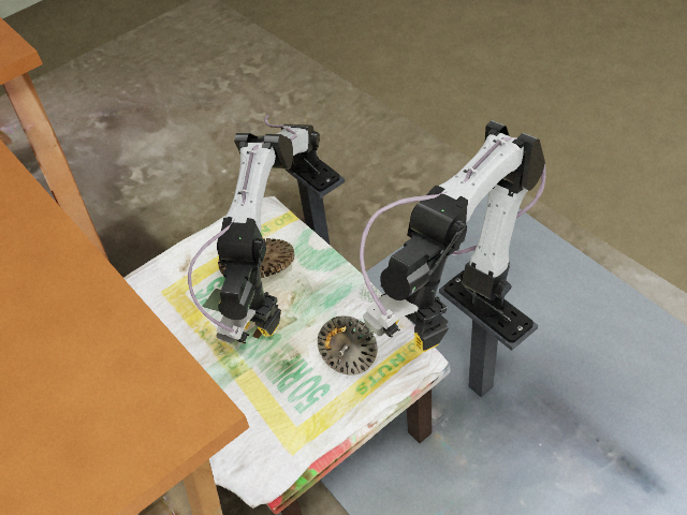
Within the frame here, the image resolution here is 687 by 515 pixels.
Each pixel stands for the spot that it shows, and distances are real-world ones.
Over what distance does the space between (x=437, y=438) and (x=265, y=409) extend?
0.477m

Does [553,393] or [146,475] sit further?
[553,393]

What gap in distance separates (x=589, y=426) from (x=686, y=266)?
575 millimetres

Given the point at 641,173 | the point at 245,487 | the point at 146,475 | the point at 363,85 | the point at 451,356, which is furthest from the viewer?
the point at 363,85

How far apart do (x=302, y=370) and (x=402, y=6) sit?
1922 mm

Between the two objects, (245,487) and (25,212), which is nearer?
(25,212)

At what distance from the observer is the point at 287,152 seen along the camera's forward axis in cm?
162.9

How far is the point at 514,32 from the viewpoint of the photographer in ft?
9.471

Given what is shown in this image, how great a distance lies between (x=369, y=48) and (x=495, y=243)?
1.623 metres

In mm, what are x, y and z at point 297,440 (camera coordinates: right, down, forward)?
(-88, 353, 1521)

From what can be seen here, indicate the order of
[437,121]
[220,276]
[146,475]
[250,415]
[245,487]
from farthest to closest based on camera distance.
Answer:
[437,121] > [220,276] > [250,415] > [245,487] > [146,475]

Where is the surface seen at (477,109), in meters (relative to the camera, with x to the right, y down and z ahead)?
(0.444, -0.491, 2.620)

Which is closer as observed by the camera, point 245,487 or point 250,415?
point 245,487

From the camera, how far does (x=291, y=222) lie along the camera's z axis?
6.217ft

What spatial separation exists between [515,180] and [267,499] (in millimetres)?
733

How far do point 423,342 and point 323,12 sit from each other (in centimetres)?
211.6

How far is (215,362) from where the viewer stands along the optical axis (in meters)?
1.655

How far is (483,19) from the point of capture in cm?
296.2

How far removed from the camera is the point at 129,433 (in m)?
0.935

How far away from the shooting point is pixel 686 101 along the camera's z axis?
253.7cm

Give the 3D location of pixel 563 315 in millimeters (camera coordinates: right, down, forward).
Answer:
(566, 151, 2032)

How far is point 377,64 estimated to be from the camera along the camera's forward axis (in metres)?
2.846

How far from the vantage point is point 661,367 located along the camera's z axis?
190.3 cm
